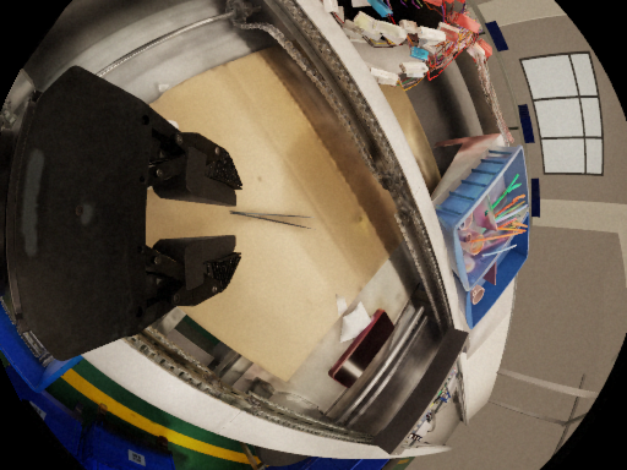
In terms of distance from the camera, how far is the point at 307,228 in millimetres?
308

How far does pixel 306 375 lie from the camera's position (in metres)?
0.34

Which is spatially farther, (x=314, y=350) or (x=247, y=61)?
(x=314, y=350)

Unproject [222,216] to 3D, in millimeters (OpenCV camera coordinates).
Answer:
(-104, -22, 249)

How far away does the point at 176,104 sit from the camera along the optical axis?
203 millimetres

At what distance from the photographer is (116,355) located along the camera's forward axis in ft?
0.34

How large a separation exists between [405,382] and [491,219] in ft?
1.67

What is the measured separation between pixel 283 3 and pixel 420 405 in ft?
2.11

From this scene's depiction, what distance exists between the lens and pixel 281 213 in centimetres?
29.1

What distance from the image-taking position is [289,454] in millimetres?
542

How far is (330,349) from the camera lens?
36.3 cm

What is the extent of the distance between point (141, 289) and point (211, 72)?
275mm

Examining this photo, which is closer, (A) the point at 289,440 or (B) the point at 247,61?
(A) the point at 289,440

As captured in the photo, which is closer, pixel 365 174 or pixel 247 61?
pixel 247 61

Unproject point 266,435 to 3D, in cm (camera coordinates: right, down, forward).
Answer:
(-4.8, 20.5, 17.2)

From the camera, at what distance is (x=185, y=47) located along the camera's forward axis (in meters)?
0.19

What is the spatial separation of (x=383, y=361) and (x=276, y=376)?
0.776ft
